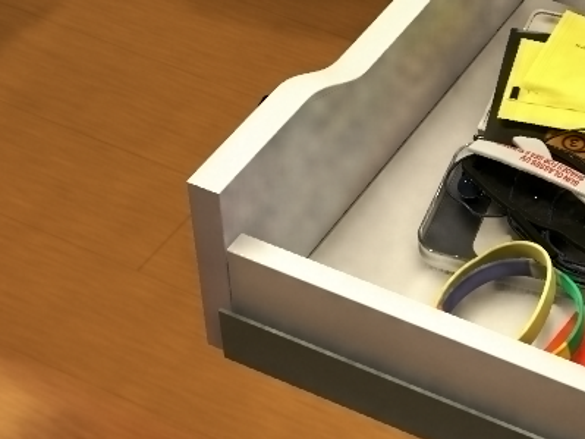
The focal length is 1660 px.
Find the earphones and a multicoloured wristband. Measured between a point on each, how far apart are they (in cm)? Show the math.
Earphones: pixel (565, 265), depth: about 77.4 cm
Multicoloured wristband: pixel (461, 285), depth: about 76.4 cm
Offset across the image: about 4.9 cm
Depth offset = 77.4 - 76.4 = 1.0 cm
Total distance = sqrt(offset across the image^2 + depth offset^2) = sqrt(4.9^2 + 1.0^2) = 5.0 cm
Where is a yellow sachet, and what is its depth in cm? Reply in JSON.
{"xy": [513, 103], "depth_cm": 84.8}
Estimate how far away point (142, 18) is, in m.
1.895
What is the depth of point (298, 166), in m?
0.746
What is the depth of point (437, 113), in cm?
87.1
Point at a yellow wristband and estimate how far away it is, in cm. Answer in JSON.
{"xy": [516, 247], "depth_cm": 76.3}
